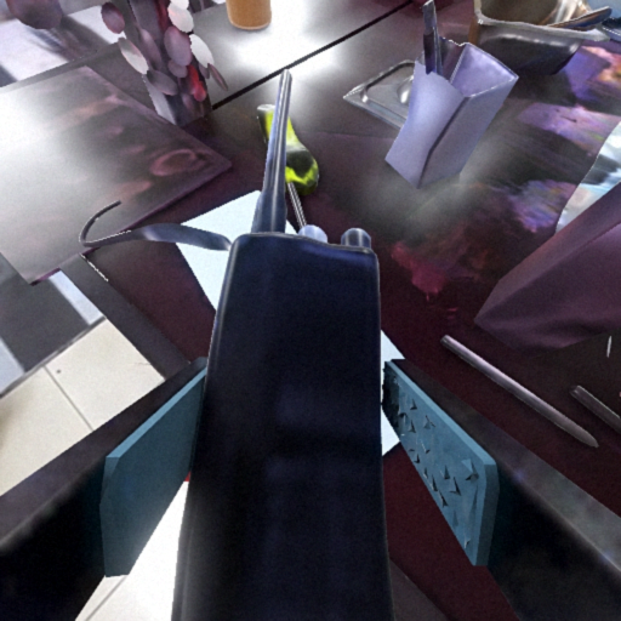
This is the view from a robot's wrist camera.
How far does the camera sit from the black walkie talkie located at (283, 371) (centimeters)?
Roughly 7.2 centimeters.
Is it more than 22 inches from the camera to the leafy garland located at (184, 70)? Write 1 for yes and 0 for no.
0
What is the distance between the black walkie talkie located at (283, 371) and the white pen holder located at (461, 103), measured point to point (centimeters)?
Close to 28.0 centimeters.
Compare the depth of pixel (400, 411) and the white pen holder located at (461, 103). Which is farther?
The white pen holder located at (461, 103) is deeper.
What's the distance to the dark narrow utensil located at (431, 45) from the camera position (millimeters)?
It's 216 millimeters away.
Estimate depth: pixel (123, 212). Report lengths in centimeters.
Roughly 28.0 centimeters from the viewpoint.
